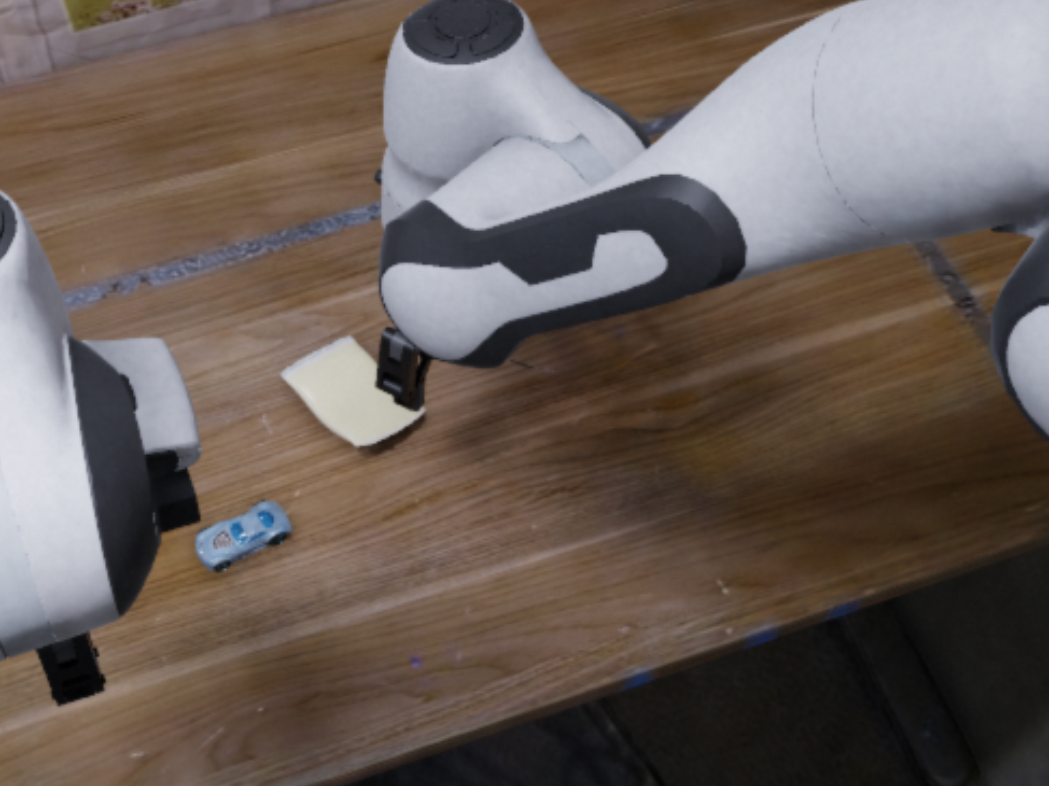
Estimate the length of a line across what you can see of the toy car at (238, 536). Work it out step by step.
Actual size ~ 7.5 cm
Edge pixels: (198, 556), (286, 514)
Size in the image = sqrt((286 - 198)**2 + (556 - 514)**2) = 98 px
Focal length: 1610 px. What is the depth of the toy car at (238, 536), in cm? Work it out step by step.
Depth = focal length * actual size / size in the image = 1610 * 7.5 / 98 = 123.2 cm
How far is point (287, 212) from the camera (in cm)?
142.8
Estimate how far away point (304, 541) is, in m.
1.240
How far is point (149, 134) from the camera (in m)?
1.481
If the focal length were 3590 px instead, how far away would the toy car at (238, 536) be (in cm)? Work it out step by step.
Depth = focal length * actual size / size in the image = 3590 * 7.5 / 98 = 274.7 cm
